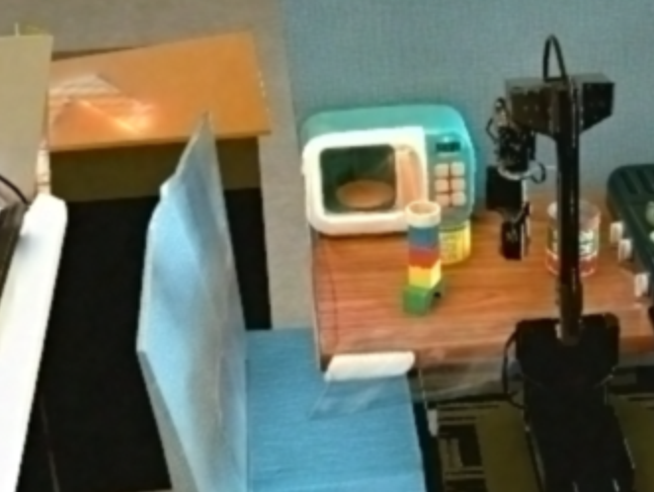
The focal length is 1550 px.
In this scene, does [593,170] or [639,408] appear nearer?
[639,408]

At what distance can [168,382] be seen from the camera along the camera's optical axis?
1.769 m

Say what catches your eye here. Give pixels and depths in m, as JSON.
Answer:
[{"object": "teal toy microwave", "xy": [402, 145], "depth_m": 2.068}]

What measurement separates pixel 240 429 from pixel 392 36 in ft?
1.866

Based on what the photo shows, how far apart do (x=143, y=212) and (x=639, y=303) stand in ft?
2.956

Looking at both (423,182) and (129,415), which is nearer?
(423,182)

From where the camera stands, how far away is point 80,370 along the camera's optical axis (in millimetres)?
2638

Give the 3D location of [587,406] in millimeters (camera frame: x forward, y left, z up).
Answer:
(1603, -272, -167)

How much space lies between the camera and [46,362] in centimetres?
262.4

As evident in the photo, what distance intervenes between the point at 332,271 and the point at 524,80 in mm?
548

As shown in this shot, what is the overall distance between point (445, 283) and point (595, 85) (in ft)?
1.712

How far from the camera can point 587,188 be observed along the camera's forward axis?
222.3cm

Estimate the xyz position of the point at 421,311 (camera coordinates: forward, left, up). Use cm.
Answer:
(193.1, -11.7, -8.1)

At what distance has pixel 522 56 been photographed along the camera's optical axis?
212.1 centimetres

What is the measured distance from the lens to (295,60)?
211.2 cm

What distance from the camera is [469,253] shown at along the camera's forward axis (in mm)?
2065

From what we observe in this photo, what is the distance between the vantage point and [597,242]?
200.4 centimetres

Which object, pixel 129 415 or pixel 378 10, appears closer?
pixel 378 10
